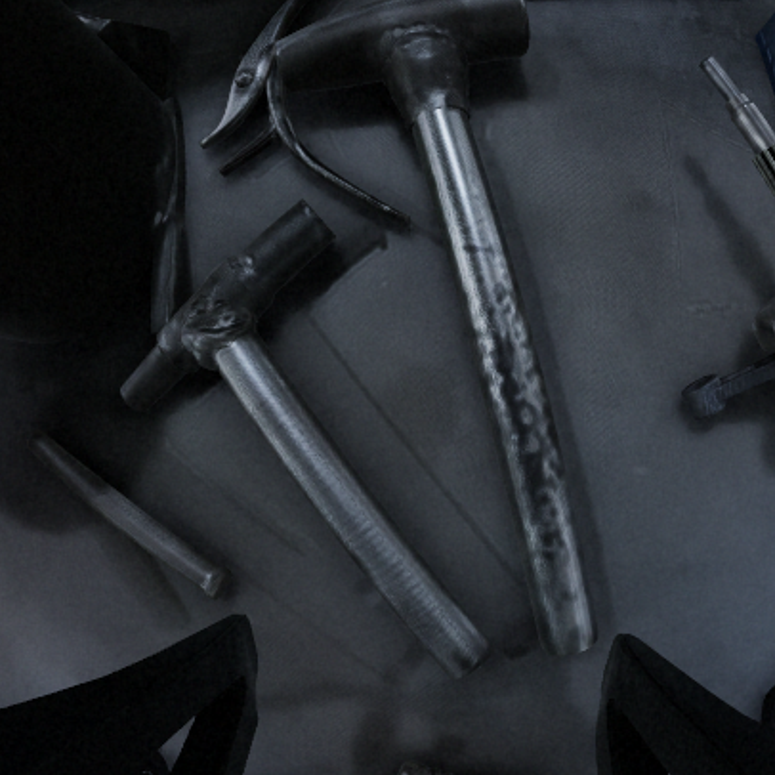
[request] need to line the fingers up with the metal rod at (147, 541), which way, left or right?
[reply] Left!
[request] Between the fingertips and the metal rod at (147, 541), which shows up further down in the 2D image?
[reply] In the 2D image, the fingertips appear further down.
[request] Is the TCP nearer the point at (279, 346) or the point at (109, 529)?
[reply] The point at (279, 346) is nearest.
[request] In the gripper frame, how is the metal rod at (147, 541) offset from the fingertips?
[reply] You'd move 0.136 metres left, 0.053 metres down and 0.109 metres forward.
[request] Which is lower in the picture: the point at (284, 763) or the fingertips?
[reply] In the picture, the point at (284, 763) appears lower than the fingertips.
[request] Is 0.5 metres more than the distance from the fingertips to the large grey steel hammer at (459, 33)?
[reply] yes
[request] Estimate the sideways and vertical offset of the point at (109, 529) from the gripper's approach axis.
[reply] The sideways and vertical offset from the gripper's axis to the point at (109, 529) is 0.171 metres left and 0.059 metres down.
